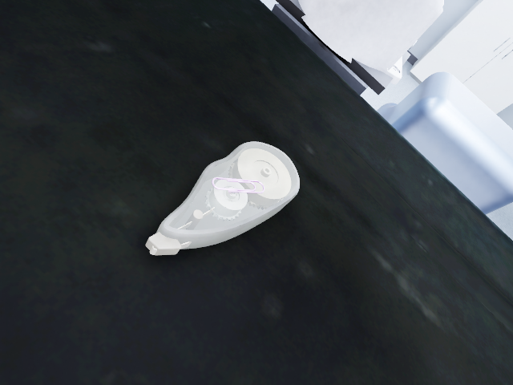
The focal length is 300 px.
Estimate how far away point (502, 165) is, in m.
0.423
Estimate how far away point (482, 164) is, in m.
0.429
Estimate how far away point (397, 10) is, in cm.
30.3
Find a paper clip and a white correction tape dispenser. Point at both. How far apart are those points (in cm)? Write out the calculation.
Paper clip: at (229, 180), depth ≈ 13.8 cm
White correction tape dispenser: at (219, 220), depth ≈ 12.5 cm
Offset across the image ≈ 1.7 cm
Depth offset = 13.8 - 12.5 = 1.3 cm
Total distance = sqrt(offset across the image^2 + depth offset^2) = sqrt(1.7^2 + 1.3^2) = 2.1 cm
